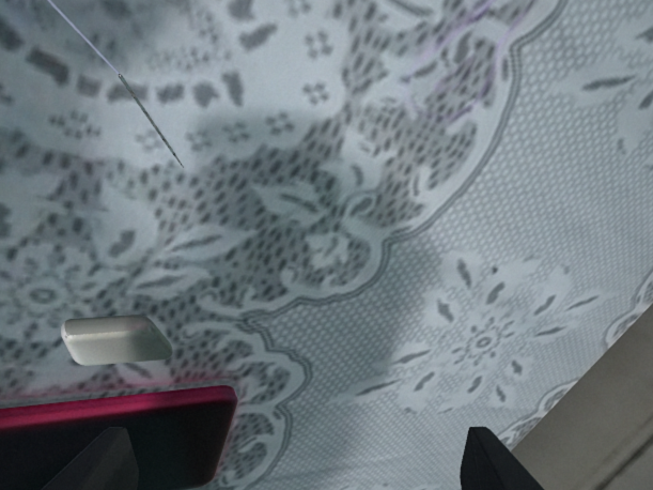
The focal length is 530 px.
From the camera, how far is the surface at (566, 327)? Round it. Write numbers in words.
thirty-seven centimetres
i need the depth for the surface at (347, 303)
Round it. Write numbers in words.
twenty-six centimetres
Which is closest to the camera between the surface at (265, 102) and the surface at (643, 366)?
the surface at (265, 102)
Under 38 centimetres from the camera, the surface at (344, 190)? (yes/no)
yes
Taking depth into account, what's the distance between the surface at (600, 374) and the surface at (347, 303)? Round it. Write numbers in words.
twenty-nine centimetres
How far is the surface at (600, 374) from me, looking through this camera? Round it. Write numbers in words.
forty-four centimetres
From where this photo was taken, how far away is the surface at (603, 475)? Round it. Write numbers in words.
forty-three centimetres
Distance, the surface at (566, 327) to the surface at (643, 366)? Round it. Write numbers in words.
ten centimetres
